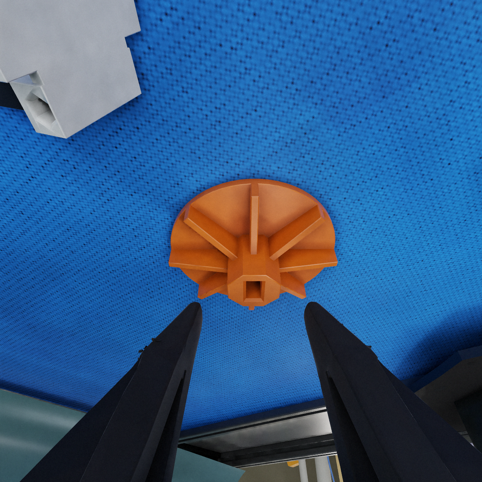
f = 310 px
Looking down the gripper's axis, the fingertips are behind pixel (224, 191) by 0.031 m.
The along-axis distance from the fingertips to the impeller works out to 0.028 m.
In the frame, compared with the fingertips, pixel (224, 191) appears higher.
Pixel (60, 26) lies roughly 0.100 m from the fingertips.
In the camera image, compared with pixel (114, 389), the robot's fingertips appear higher.
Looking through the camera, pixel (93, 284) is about 0.170 m away.
